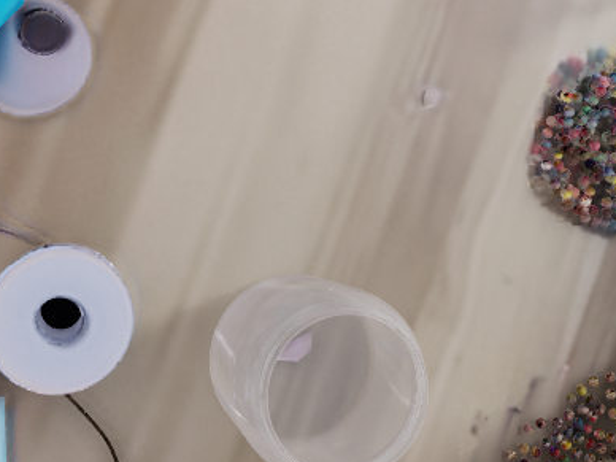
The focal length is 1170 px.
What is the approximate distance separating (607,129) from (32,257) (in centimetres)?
28.9

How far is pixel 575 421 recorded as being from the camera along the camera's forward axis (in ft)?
1.91

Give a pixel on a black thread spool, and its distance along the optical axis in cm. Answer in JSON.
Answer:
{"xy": [78, 300], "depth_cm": 47.7}

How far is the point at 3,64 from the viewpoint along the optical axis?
20.79 inches

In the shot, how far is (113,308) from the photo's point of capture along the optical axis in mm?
480

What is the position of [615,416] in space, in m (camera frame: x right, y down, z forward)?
(0.153, 0.093, 0.587)

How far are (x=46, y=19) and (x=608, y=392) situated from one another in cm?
32.6

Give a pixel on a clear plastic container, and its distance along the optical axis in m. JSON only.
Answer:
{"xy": [356, 353], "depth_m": 0.563}

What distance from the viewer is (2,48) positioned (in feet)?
1.73

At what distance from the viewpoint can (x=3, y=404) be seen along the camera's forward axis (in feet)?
1.75

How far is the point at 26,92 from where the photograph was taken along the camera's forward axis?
0.53 metres

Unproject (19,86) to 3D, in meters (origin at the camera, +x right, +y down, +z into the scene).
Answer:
(-0.130, -0.065, 0.530)

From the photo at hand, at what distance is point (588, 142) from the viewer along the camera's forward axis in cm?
57.1

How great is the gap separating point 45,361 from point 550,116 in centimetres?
26.9

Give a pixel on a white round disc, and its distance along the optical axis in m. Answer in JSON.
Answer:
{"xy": [45, 80], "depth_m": 0.532}

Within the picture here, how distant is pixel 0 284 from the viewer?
0.47 meters
